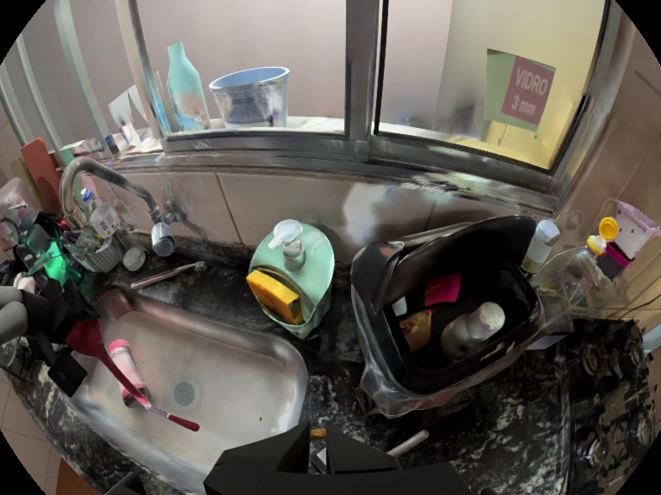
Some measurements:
Query: gripper axis vs the mint soap dispenser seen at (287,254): inside 0.05 m? Answer yes or no.
Result: no
Query: What's the depth to the mint soap dispenser? In metres, please. No need to be exact.
Result: It's about 0.31 m away.
Query: quick check: the black bin seen at (429,383) left or right of the tool tip
Result: It's right for the black bin seen at (429,383).
Query: Looking through the wrist camera, do I go up or down to face the small white bottle seen at (465,333) head-on?
Result: Up, in the camera frame.
